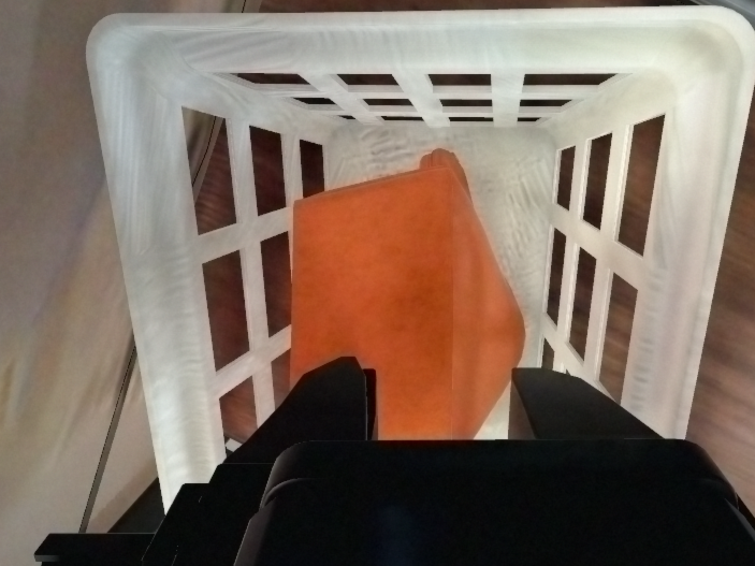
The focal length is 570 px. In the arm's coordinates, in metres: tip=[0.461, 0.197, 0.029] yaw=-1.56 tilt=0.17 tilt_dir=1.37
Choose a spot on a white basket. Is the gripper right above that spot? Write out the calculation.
White basket: at (155, 218)
Where the gripper would land: (445, 368)
Error right in the image ≈ -0.056 m
Error up in the image ≈ 0.030 m
Image right, in the arm's axes = (cos(yaw), sin(yaw)) = (cos(-1.56), sin(-1.56)) = (0.011, -1.000)
Image up, in the arm's axes = (-sin(yaw), cos(yaw)) = (1.000, 0.011)
Move = error right · image right + error up · image up = -0.056 · (0.011, -1.000) + 0.030 · (1.000, 0.011) = (0.029, 0.056) m
Target = tip + move = (0.461, 0.197) + (0.029, 0.056) = (0.490, 0.253) m
Length of the move = √(0.029² + 0.056²) = 0.063 m
Lined up (within 0.02 m)? 0.063 ≥ 0.02, so no
